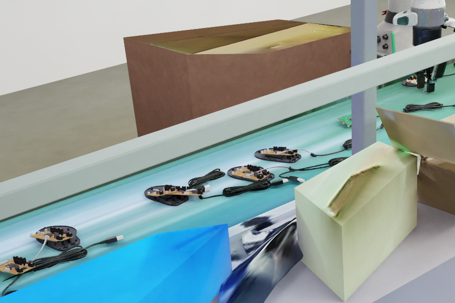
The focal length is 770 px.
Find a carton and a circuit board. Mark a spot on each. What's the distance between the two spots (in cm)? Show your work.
Carton: pixel (333, 226), depth: about 116.5 cm
Circuit board: pixel (256, 175), depth: about 163.6 cm
Gap in the image plane: about 14.2 cm
Depth gap = 163.6 - 116.5 = 47.1 cm
Straight-line distance = sqrt(gap in the image plane^2 + depth gap^2) = sqrt(14.2^2 + 47.1^2) = 49.2 cm
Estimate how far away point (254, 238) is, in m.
1.40
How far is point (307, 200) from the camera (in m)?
1.23
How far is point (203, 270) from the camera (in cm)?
119.1
